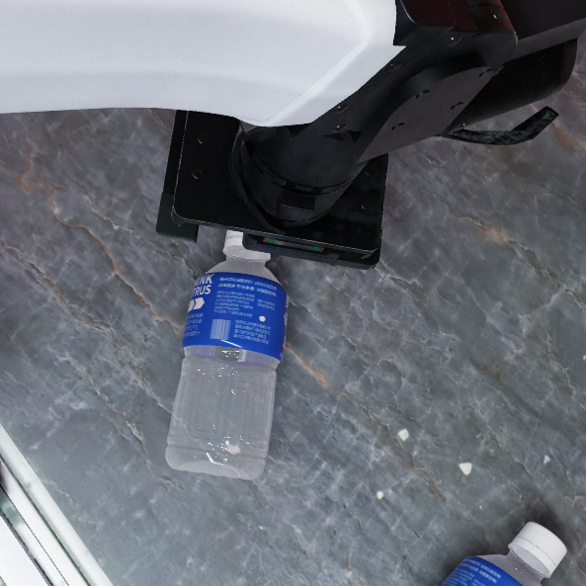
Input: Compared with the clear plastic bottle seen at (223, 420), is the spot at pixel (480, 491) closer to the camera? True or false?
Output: False.
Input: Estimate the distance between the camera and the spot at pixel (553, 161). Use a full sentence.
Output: The z-distance from the camera to the spot at pixel (553, 161) is 0.64 m.
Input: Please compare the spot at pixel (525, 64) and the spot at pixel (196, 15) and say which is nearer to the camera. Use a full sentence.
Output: Between the spot at pixel (196, 15) and the spot at pixel (525, 64), the nearer to the camera turns out to be the spot at pixel (196, 15).
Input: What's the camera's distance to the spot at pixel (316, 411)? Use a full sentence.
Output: The z-distance from the camera to the spot at pixel (316, 411) is 0.56 m.
